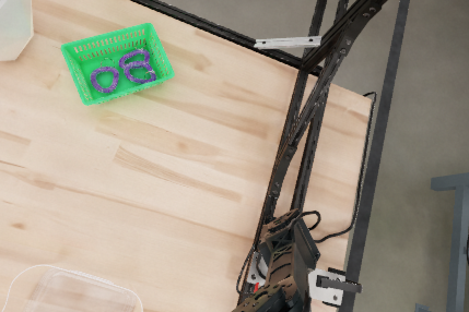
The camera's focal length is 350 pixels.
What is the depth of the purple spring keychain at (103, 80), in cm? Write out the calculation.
True size ≈ 4.9 cm
Edge pixels: (100, 91), (108, 66)
Apparent size = √((108 − 100)² + (91 − 66)²) = 26 px
Depth = focal length × true size ÷ apparent size = 350 × 4.9 ÷ 26 = 66.0 cm
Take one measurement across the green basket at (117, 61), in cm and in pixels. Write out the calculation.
True size ≈ 15.6 cm
Edge pixels: (72, 77), (162, 47)
Apparent size = √((162 − 72)² + (77 − 47)²) = 95 px
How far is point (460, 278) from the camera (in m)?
1.492
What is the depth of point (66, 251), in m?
0.560
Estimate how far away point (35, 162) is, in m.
0.582
